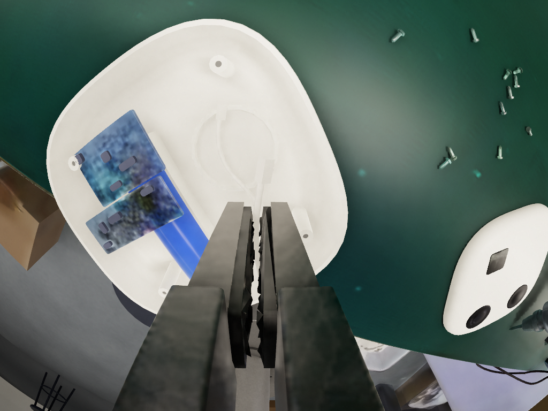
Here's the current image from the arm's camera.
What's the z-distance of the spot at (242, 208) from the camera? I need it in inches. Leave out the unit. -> 2.7
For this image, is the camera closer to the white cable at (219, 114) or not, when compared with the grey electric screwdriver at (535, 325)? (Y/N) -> Y
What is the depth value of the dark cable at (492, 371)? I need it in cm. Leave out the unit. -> 31.2
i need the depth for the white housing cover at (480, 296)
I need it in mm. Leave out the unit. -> 142
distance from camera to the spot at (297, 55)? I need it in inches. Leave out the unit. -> 3.8
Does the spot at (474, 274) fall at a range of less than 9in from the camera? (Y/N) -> Y
